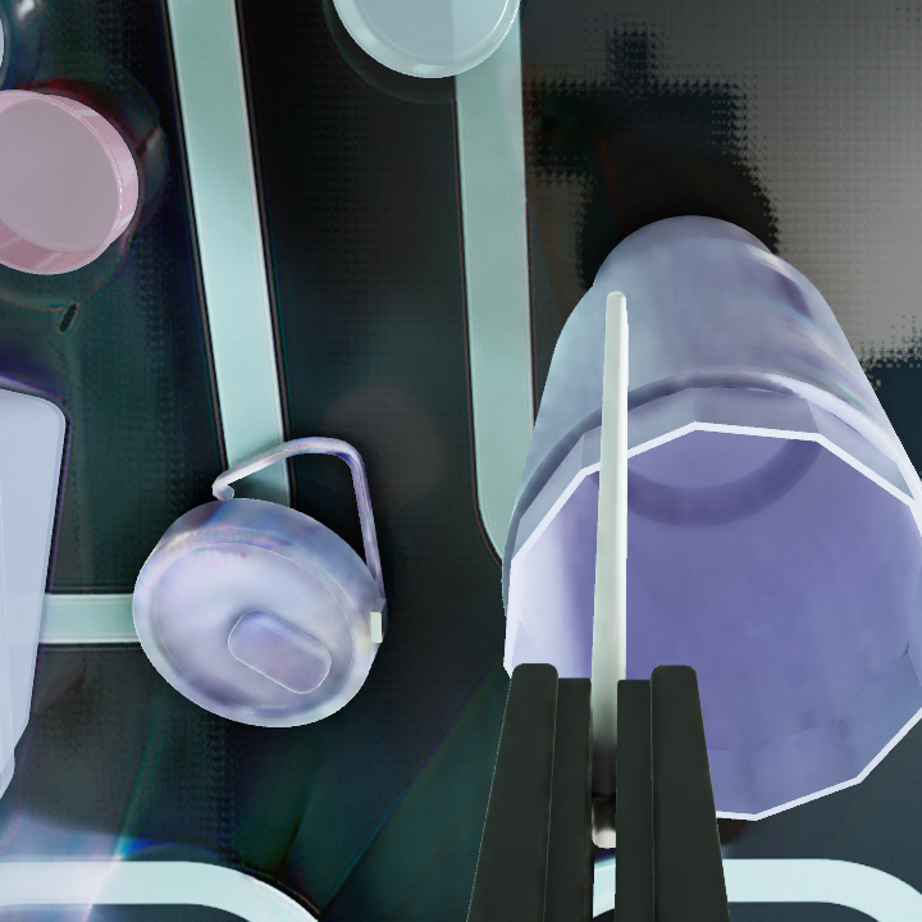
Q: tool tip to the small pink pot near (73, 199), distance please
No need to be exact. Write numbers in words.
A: Thirty-nine centimetres.
